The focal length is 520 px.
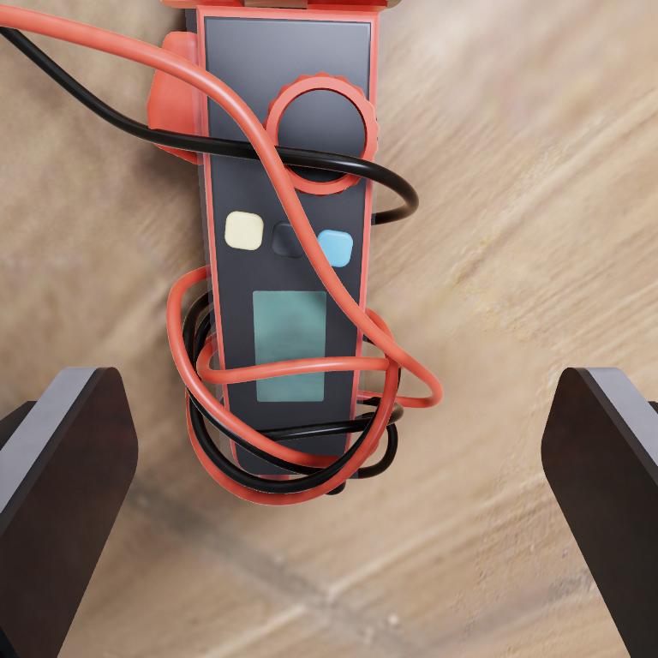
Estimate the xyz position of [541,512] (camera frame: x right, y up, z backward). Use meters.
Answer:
(0.102, -0.088, -0.251)

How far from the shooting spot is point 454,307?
0.188 m

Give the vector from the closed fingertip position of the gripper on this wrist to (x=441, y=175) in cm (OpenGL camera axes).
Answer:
(3.3, 6.1, -7.5)

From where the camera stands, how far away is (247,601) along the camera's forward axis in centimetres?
28.3

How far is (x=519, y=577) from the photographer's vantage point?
279 mm

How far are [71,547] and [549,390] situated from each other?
0.188 metres

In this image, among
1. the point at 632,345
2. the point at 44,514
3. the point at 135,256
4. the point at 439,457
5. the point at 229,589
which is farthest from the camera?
the point at 229,589

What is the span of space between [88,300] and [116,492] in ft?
0.387

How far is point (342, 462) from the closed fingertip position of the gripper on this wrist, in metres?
0.053

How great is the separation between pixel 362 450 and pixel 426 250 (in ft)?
0.247

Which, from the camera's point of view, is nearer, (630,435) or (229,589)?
(630,435)

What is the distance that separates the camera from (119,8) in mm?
136

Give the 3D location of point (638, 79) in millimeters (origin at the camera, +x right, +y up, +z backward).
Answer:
(89, 71, -149)

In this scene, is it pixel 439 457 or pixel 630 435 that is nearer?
pixel 630 435

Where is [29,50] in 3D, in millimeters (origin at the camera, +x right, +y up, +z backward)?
(-69, 64, -120)

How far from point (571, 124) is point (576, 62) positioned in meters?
0.017

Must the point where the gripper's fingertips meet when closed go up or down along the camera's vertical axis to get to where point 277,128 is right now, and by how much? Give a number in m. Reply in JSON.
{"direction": "up", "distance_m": 0.055}

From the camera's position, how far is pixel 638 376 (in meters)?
0.208

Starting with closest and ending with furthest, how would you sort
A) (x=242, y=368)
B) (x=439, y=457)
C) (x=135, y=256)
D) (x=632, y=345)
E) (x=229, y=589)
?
(x=242, y=368), (x=135, y=256), (x=632, y=345), (x=439, y=457), (x=229, y=589)

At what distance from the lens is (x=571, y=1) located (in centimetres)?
13.8

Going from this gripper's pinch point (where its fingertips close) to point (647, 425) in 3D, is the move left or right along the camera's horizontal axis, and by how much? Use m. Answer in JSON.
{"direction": "right", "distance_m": 0.039}

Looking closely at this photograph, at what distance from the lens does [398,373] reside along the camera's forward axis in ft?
0.470

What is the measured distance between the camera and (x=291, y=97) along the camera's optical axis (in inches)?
4.20

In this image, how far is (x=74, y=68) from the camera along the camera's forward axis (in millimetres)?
143

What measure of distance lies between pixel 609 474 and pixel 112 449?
2.79 inches

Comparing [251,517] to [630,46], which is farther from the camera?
[251,517]
